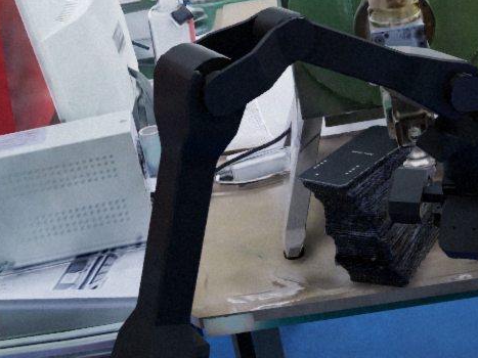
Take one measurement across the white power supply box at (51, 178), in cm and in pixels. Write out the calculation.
Actual size ≈ 17.1 cm
Edges: (41, 127), (68, 260)
Apparent size = √((68 - 41)² + (260 - 127)²) = 136 px
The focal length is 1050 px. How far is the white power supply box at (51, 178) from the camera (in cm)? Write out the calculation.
Distance from the camera = focal length · actual size / apparent size = 1050 · 17.1 / 136 = 132.0 cm
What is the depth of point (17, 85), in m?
1.567
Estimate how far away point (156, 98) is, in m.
0.878
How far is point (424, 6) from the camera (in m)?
1.160
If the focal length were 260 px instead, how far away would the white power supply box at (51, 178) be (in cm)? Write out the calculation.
Distance from the camera = focal length · actual size / apparent size = 260 · 17.1 / 136 = 32.7 cm
